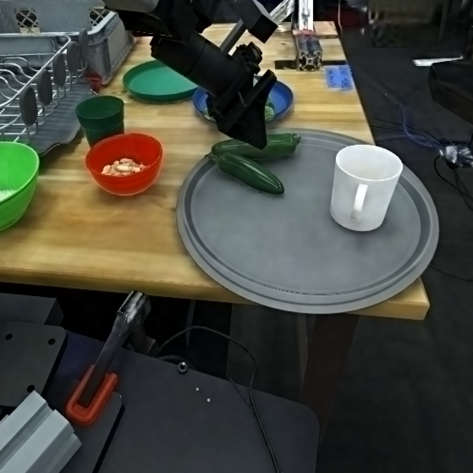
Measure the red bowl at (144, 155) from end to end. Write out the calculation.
Actual size ≈ 10.3 cm
Opposite edges: (86, 164), (161, 164)
Apparent size = 161 - 86 = 75 px
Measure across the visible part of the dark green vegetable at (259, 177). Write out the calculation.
Actual size ≈ 11.4 cm
Opposite edges: (217, 155), (284, 191)
Apparent size = √((284 - 217)² + (191 - 155)²) = 76 px
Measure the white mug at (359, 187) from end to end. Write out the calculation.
Actual size ≈ 10.6 cm
Opposite edges: (345, 227), (375, 146)
Apparent size = √((375 - 345)² + (227 - 146)²) = 86 px
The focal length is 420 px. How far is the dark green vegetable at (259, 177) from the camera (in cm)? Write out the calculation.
Depth = focal length · actual size / apparent size = 420 · 11.4 / 76 = 63.0 cm
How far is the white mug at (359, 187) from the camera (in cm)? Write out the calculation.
Depth = focal length · actual size / apparent size = 420 · 10.6 / 86 = 51.8 cm
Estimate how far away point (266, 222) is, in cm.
54.3
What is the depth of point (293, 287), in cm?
46.0
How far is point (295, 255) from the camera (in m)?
0.49
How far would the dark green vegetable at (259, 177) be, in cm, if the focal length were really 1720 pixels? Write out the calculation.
Depth = focal length · actual size / apparent size = 1720 · 11.4 / 76 = 258.0 cm
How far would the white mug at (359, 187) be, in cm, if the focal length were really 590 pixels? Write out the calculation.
Depth = focal length · actual size / apparent size = 590 · 10.6 / 86 = 72.7 cm
